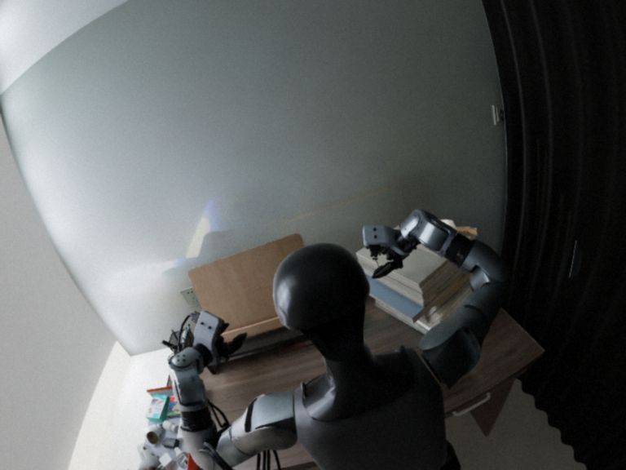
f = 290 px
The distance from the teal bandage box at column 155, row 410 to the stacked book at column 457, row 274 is 100.8 cm.
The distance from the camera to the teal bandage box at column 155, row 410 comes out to 72.4 cm.
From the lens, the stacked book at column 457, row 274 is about 71.6 cm away.
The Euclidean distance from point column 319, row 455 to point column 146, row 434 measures 65.2 cm.
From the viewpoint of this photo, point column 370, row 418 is 30.4 cm away.
